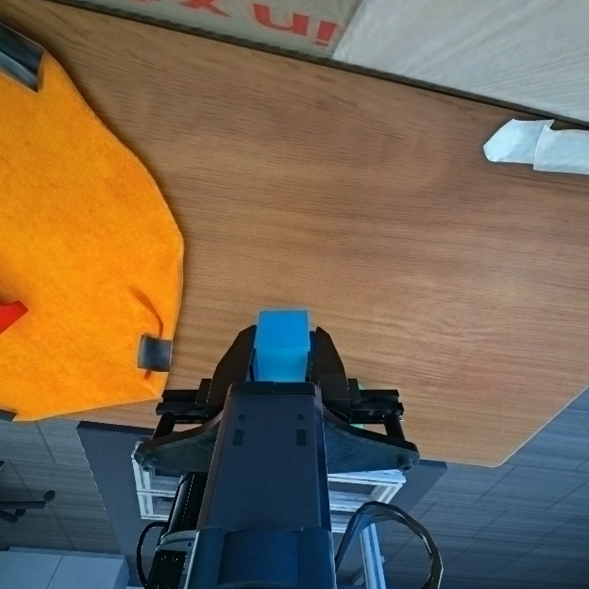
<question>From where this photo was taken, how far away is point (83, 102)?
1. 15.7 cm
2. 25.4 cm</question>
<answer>1. 15.7 cm</answer>
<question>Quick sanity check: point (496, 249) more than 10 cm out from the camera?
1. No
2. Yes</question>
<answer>2. Yes</answer>
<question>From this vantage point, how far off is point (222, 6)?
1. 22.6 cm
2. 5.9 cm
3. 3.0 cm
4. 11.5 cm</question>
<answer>4. 11.5 cm</answer>
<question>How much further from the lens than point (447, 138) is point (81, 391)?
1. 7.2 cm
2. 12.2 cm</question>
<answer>2. 12.2 cm</answer>
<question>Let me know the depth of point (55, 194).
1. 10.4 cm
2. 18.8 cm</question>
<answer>2. 18.8 cm</answer>
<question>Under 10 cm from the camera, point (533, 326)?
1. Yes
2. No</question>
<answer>2. No</answer>
